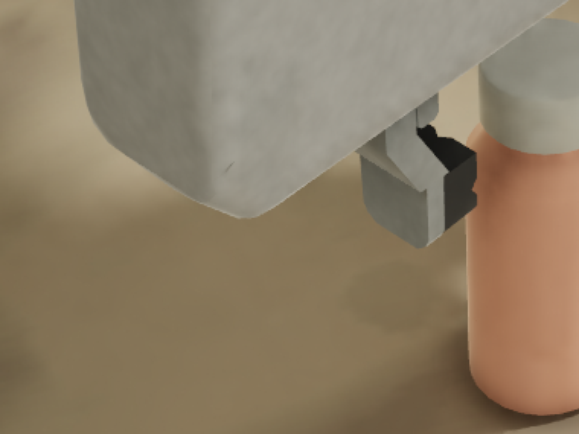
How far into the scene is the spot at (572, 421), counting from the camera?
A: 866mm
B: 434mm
B: 434mm
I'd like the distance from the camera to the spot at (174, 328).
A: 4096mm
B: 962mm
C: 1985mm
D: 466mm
D: 466mm
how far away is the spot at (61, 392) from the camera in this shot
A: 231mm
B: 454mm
B: 454mm
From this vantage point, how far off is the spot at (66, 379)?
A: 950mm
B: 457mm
B: 457mm
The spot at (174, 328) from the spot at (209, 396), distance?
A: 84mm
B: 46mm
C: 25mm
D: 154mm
C: 25mm
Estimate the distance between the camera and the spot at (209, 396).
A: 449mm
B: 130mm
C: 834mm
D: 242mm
A: 449mm
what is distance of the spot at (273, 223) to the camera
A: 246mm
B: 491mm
B: 491mm
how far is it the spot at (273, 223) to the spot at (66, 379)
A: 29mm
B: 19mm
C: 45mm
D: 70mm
D: 70mm
